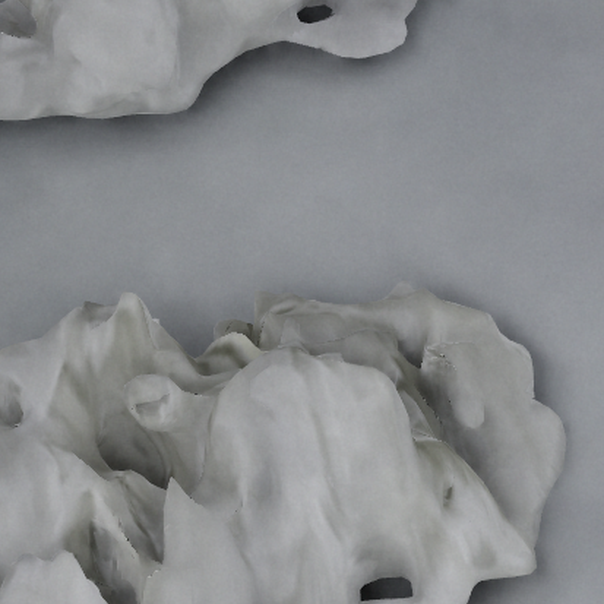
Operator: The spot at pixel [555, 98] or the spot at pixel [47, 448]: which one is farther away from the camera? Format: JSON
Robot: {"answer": "spot at pixel [555, 98]"}
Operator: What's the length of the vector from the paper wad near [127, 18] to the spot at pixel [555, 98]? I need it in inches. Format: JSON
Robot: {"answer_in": 2.7}
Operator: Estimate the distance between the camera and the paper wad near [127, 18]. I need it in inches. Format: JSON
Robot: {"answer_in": 23.0}
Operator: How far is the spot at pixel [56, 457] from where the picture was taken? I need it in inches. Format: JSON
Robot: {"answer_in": 20.7}
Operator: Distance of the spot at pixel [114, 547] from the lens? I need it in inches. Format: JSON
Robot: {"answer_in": 20.8}
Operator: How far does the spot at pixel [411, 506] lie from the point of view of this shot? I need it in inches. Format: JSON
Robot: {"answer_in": 21.0}
